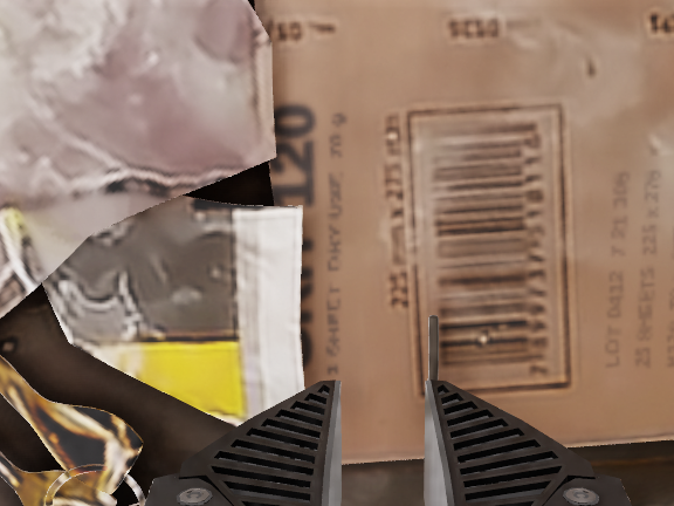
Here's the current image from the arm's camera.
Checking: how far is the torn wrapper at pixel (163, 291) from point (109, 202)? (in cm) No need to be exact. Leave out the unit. 3
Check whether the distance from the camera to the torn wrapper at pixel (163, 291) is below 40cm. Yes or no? Yes.
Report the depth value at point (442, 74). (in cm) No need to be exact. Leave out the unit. 23
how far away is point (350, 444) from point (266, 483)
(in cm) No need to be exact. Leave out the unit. 9
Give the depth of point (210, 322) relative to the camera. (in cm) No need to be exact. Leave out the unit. 24
